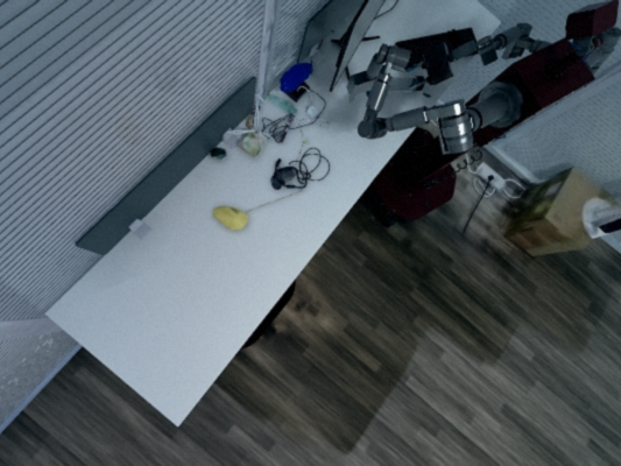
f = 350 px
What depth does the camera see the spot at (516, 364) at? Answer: 2.32 meters
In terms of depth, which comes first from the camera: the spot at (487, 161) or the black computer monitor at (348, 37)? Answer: the black computer monitor at (348, 37)
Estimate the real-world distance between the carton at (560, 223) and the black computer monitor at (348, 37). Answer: 1.79 meters
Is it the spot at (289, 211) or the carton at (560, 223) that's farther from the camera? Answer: the carton at (560, 223)
